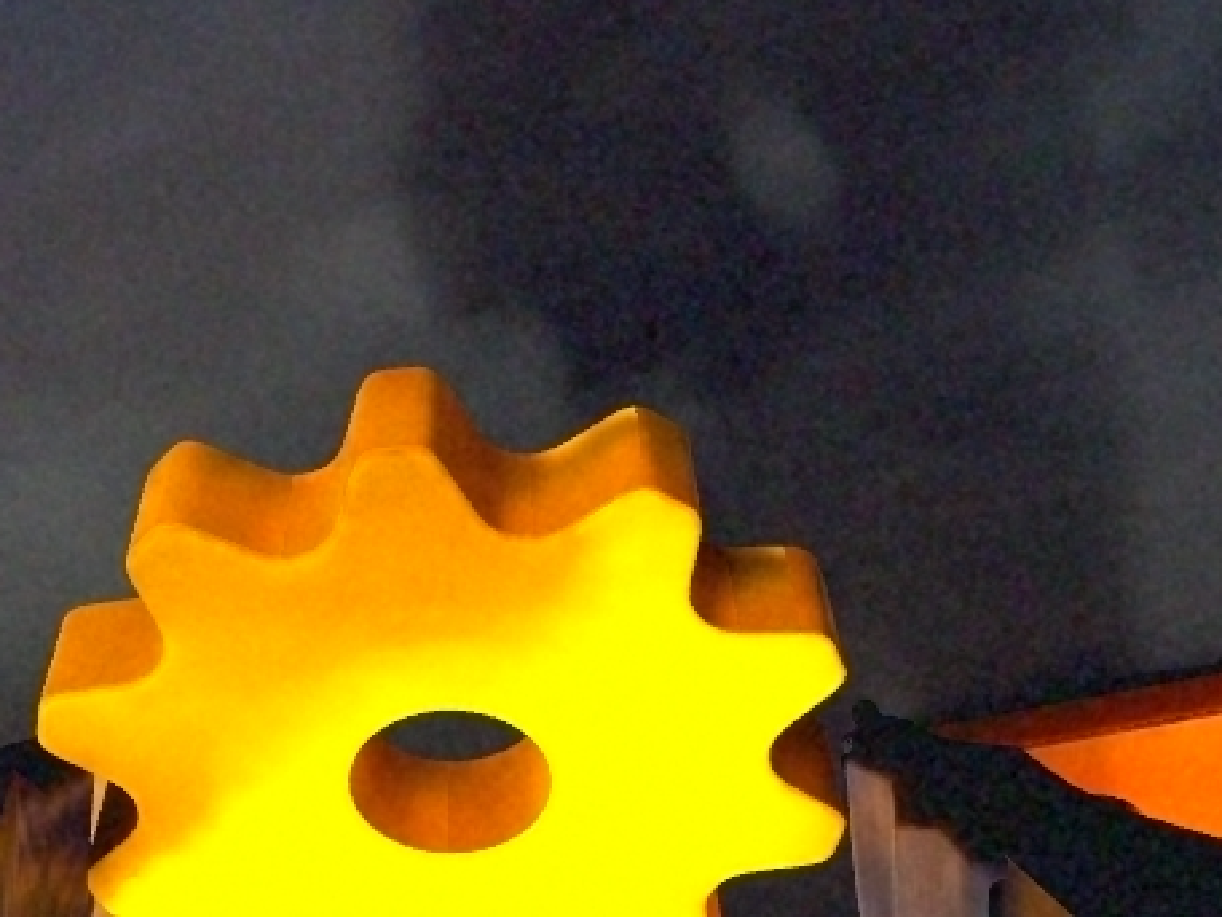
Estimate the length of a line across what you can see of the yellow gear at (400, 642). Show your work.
Physical span ~ 5.0 cm
Endpoints: (56, 642), (838, 642)
Span in the image = 838 - 56 = 782 px
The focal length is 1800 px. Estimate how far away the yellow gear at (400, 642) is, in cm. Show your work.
Distance = focal length * physical span / span in the image = 1800 * 5.0 / 782 = 11.5 cm
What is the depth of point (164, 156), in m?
0.15
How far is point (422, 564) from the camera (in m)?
0.11
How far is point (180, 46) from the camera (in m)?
0.14
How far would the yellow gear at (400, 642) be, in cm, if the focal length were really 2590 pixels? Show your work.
Distance = focal length * physical span / span in the image = 2590 * 5.0 / 782 = 16.6 cm
